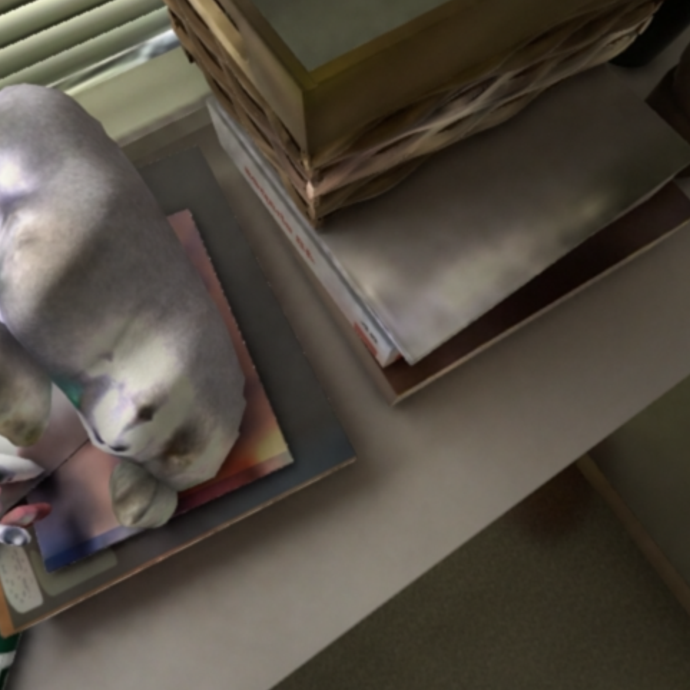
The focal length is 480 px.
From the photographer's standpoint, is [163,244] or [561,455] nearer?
[163,244]

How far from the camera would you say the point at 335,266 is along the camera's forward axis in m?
0.319

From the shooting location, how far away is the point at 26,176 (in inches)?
9.37

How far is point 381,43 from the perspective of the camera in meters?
0.199

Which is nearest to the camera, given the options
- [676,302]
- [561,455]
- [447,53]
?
[447,53]

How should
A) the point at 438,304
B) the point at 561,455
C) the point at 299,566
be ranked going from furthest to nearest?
1. the point at 561,455
2. the point at 299,566
3. the point at 438,304

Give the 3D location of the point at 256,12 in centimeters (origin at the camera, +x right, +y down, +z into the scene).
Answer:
(-3.8, -14.2, 20.2)

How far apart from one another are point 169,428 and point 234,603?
0.565 ft

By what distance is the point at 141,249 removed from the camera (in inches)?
9.98

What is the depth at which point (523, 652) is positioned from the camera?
131.3 cm

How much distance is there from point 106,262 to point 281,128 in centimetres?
11.2

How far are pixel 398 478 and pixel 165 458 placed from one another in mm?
186

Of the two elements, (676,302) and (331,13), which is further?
(676,302)

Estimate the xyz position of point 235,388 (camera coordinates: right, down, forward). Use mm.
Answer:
(-68, 27, 297)

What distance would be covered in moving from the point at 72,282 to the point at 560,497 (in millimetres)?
1501

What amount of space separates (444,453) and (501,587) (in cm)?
118.7

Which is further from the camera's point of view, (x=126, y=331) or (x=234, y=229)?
(x=234, y=229)

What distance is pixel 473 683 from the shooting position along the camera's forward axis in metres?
1.290

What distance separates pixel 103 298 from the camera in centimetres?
24.0

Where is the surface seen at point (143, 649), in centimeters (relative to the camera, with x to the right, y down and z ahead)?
(-14.5, 21.9, 34.8)

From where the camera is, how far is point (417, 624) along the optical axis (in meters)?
1.324

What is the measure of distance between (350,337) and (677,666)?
61.29 inches

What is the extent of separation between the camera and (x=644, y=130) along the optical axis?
1.125 ft
